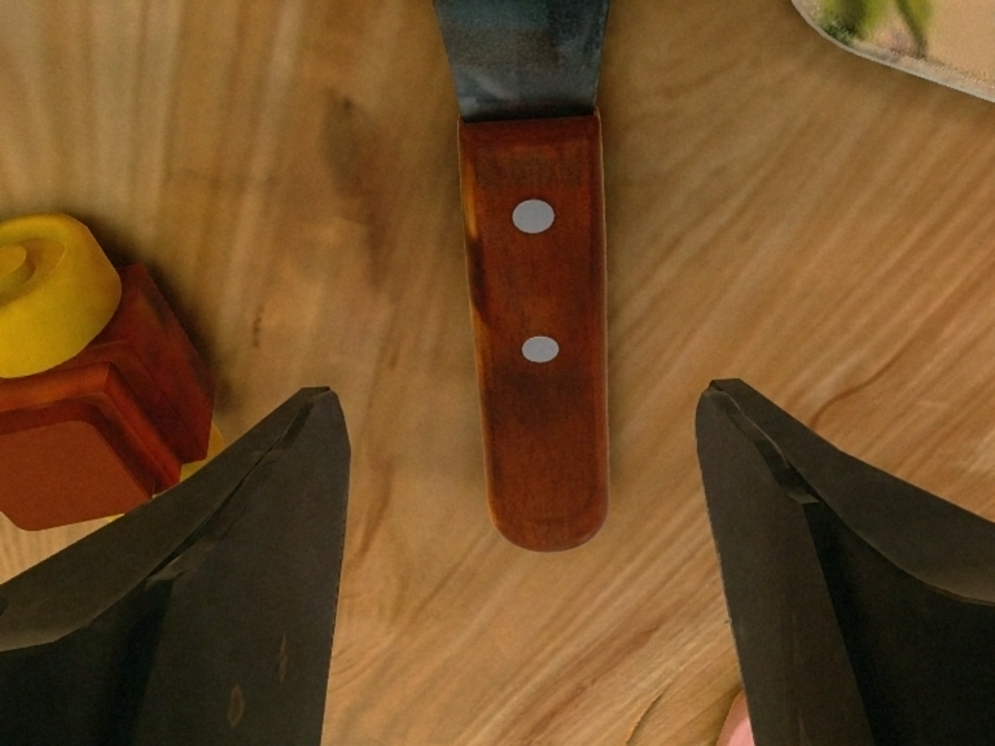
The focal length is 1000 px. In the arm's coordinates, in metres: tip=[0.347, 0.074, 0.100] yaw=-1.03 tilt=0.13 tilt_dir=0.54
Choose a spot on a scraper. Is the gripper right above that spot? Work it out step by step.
Scraper: at (534, 415)
Where the gripper would land: (511, 229)
Error right in the image ≈ 0.002 m
Error up in the image ≈ -0.048 m
Image right, in the arm's axes = (cos(yaw), sin(yaw)) = (cos(-1.03), sin(-1.03)) = (0.515, -0.857)
Image up, in the arm's axes = (-sin(yaw), cos(yaw)) = (0.857, 0.515)
Move = error right × image right + error up × image up = 0.002 × (0.515, -0.857) + (-0.048) × (0.857, 0.515) = (-0.040, -0.026) m
Target = tip + move = (0.347, 0.074) + (-0.040, -0.026) = (0.307, 0.048) m
Distance to move = √((-0.040)² + (-0.026)²) = 0.048 m
Lined up (within 0.02 m)? 0.048 ≥ 0.02, so no
